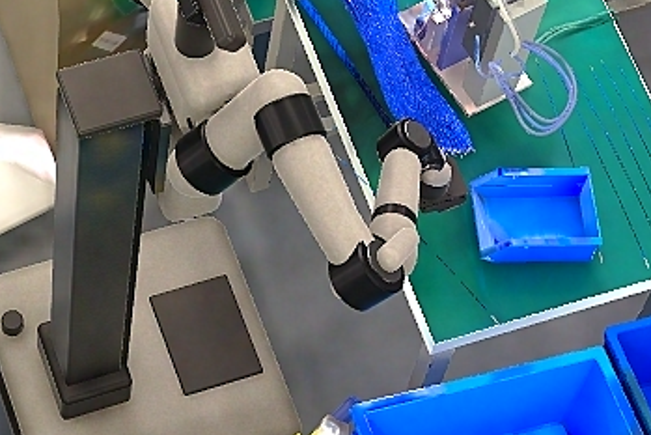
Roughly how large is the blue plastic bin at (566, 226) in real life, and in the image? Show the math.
True size ≈ 18.8 cm
Edge pixels: (473, 214), (596, 214)
Apparent size = 596 − 473 = 123 px
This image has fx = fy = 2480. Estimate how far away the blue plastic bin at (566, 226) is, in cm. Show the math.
Depth = focal length × true size / apparent size = 2480 × 18.8 / 123 = 379.1 cm
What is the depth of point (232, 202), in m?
4.806
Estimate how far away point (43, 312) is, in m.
4.458
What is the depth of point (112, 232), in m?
3.811
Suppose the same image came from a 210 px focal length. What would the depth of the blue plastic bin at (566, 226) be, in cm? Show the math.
Depth = focal length × true size / apparent size = 210 × 18.8 / 123 = 32.1 cm
